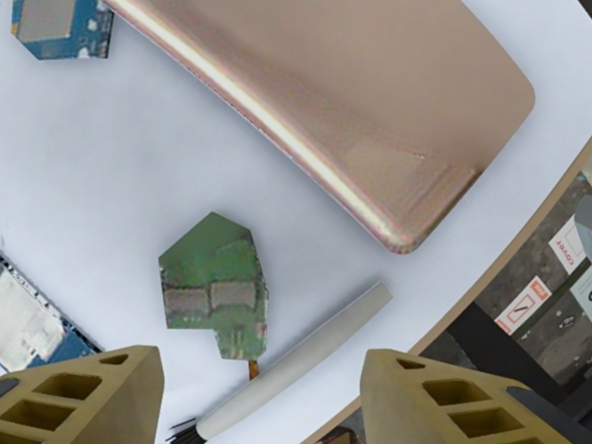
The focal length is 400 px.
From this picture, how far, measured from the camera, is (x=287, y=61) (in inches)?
4.86

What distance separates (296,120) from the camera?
0.127 metres

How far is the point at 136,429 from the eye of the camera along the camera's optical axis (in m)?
0.070

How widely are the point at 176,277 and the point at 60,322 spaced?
0.176 feet

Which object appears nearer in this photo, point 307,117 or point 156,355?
point 156,355

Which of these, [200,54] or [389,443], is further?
[200,54]

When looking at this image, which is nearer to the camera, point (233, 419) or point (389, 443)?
point (389, 443)

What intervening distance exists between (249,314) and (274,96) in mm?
77

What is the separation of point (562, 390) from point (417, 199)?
0.217 m

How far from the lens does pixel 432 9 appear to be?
12.5 cm

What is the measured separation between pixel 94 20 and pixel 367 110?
10.2 cm

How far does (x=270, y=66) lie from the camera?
123 millimetres

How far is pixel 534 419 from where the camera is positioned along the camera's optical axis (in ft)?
0.173

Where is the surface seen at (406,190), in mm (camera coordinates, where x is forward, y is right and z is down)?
(135, 38, -11)

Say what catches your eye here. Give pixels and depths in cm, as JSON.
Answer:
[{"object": "small green circuit board", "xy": [217, 272], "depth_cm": 13.9}, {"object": "blue circuit board", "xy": [36, 332], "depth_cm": 13.5}, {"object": "rose gold rounded slab", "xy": [313, 62], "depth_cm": 12.4}]

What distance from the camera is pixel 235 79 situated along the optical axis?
12.2 cm

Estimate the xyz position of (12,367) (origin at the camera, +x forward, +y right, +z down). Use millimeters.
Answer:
(137, -124, 64)

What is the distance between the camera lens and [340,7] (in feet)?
0.401
